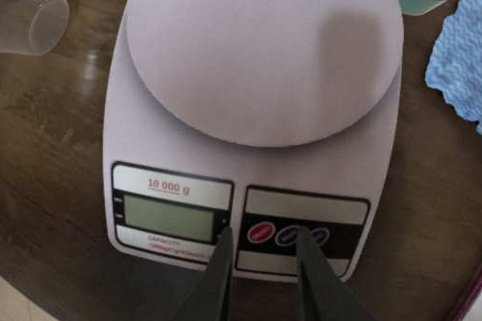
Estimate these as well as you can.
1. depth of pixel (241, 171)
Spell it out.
one hundred twenty-six millimetres
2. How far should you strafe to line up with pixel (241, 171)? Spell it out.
left by eleven millimetres
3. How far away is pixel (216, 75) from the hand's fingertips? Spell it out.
seventy-five millimetres
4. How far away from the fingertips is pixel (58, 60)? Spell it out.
one hundred eighty millimetres
